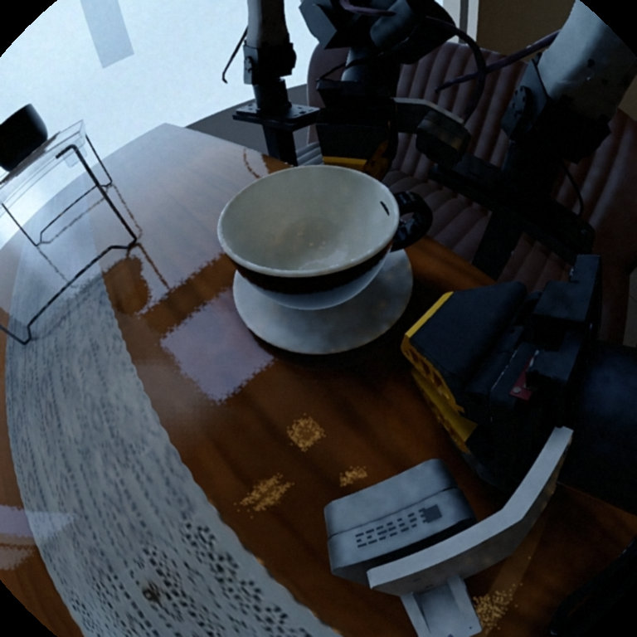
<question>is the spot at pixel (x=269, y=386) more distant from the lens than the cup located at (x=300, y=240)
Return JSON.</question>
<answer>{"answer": false}</answer>
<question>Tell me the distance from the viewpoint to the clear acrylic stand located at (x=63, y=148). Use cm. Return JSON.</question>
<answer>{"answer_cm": 14.3}</answer>
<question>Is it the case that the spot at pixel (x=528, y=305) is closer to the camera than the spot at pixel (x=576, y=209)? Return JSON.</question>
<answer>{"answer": true}</answer>
